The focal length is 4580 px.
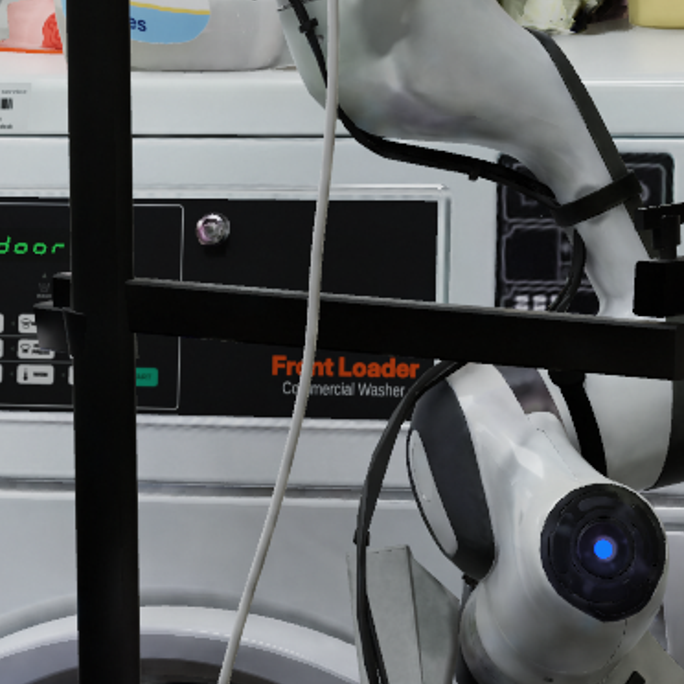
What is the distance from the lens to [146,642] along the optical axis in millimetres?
2780

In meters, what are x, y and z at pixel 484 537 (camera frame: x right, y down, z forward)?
(0.075, 0.103, 2.420)

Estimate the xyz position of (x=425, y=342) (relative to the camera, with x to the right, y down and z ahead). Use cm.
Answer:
(3.5, 0.0, 190.3)

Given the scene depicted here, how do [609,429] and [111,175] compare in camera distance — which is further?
[609,429]

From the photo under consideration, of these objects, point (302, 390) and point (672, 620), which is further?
point (672, 620)

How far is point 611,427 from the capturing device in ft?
8.00

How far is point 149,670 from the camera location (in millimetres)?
2798

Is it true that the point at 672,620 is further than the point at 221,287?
Yes

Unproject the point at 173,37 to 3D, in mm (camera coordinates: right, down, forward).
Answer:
(-103, -187, 2811)

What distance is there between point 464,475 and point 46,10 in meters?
0.69

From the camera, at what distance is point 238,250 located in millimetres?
2787

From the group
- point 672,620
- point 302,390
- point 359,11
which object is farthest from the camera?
point 672,620

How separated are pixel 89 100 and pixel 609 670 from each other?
2.163 ft

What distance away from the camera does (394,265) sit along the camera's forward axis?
275.6 centimetres

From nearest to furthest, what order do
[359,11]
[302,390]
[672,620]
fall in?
[302,390]
[359,11]
[672,620]

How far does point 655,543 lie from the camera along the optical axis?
7.826 feet

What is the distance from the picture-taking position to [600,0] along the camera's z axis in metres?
2.99

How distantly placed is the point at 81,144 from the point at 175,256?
2.790 ft

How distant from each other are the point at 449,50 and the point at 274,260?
39.5 cm

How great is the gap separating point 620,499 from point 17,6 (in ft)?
2.57

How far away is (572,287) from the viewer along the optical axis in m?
2.48

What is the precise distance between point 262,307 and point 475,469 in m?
0.51

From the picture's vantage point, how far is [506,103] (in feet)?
7.97
